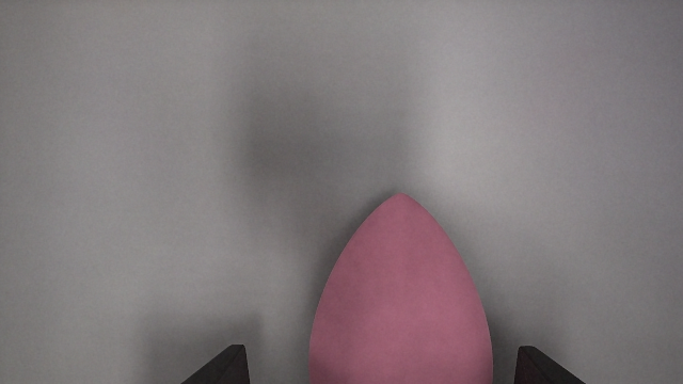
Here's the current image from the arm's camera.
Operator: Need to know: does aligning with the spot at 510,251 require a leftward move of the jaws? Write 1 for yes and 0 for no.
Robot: 0
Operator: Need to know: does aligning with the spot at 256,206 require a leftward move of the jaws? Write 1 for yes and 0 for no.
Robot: 1
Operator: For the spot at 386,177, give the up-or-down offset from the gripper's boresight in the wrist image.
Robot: 2.8 centimeters up
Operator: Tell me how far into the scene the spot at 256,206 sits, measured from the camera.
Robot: approximately 13.6 centimeters
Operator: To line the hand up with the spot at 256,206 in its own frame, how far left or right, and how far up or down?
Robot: 3.1 centimeters left; 2.0 centimeters up
